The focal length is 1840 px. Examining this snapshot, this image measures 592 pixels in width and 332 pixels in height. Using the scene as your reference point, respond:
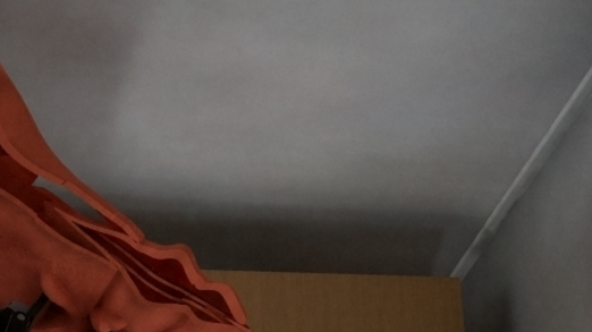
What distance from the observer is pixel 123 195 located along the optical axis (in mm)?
1767

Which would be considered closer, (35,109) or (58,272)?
(58,272)

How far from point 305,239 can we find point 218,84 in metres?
0.35

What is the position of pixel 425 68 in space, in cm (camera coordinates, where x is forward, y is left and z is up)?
(152.8, -10.8, 8.1)

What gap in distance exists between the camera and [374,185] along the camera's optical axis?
5.727ft

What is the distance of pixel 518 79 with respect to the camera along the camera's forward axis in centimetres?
154.7

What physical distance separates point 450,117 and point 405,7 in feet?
0.66

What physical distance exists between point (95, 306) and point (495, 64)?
46.9 centimetres

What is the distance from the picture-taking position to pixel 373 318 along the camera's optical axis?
5.646 feet

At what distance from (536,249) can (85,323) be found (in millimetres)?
611

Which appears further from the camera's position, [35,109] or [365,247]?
[365,247]

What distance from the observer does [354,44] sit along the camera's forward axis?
149.0 cm

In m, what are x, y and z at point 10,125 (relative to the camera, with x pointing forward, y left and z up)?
(1.224, 0.190, 0.027)

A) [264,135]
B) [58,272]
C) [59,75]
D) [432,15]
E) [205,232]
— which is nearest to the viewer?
[58,272]

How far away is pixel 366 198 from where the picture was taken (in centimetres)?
177.5

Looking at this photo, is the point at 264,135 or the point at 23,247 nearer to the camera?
the point at 23,247

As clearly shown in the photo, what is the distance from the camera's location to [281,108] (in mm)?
1595

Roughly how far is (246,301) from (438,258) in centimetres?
28.8

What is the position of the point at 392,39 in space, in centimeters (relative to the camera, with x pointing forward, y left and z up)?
(148.1, -7.8, 10.2)

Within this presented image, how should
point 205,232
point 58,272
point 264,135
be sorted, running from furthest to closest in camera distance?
point 205,232, point 264,135, point 58,272

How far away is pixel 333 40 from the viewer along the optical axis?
1.48 meters

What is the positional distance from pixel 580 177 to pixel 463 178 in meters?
0.17

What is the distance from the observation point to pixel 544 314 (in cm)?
166.5
